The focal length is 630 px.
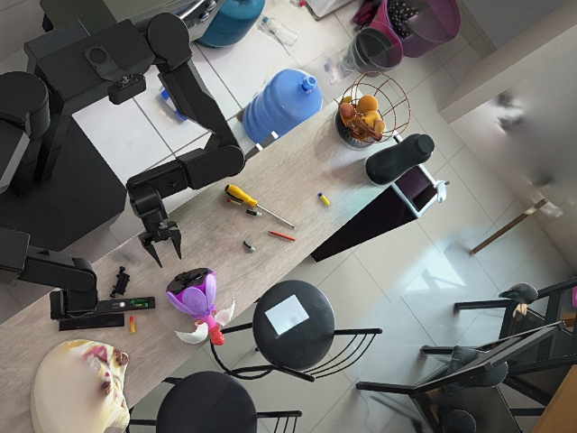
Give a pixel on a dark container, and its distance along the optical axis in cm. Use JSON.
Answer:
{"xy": [419, 151], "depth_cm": 201.5}

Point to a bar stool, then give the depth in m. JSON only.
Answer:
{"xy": [216, 403], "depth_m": 2.040}

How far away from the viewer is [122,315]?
1.69m

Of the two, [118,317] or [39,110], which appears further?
[118,317]

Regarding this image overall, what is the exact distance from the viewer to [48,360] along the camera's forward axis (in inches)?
61.89

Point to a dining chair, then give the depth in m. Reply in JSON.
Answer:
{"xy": [479, 405], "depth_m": 2.870}

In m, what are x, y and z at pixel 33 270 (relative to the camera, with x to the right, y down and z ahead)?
(-0.519, 0.109, 1.275)

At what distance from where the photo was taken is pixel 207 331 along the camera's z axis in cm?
174.0

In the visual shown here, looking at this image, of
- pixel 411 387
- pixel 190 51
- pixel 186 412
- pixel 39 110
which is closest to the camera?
pixel 39 110

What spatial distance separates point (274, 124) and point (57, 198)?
1.09 meters

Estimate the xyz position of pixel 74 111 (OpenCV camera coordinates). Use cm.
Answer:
(-51.6, -25.3, 150.7)

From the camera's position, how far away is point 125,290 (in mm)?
1712

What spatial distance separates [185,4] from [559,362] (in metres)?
2.15

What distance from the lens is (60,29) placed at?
1.57 m

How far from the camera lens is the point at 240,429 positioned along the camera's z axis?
6.738 ft

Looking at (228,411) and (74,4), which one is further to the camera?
(74,4)

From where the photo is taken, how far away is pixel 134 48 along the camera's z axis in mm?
1515

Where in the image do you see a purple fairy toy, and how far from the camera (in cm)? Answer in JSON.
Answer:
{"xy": [203, 290], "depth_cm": 167.8}

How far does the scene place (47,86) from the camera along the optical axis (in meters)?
1.42

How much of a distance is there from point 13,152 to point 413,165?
1.25 m

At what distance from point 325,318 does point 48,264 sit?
1.23m
